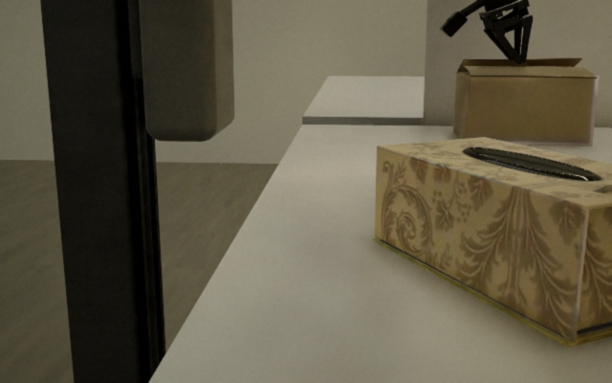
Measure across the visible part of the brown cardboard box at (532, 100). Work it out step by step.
True size ≈ 23.9 cm
Opposite edges: (454, 99), (596, 102)
Size in pixels = √((596 - 454)² + (102 - 99)²) = 142 px
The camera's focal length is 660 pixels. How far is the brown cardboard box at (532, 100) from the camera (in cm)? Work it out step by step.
Distance = focal length · true size / size in pixels = 660 · 23.9 / 142 = 111.1 cm
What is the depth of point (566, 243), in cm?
39.0
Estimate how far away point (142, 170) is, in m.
0.933
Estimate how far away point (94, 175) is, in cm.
89.3
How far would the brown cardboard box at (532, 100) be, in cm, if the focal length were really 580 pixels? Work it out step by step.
Distance = focal length · true size / size in pixels = 580 · 23.9 / 142 = 97.6 cm
